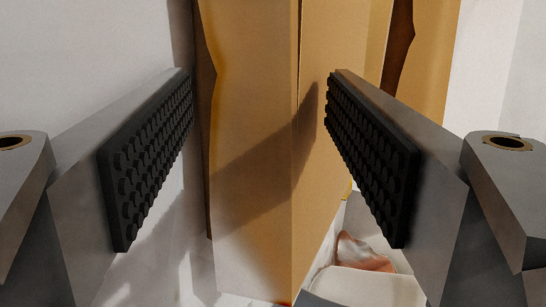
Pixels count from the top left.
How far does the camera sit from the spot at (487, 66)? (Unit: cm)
38.6
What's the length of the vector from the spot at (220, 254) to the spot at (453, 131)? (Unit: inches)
13.4
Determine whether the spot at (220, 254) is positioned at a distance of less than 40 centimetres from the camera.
Yes
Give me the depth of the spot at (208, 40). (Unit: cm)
11.5
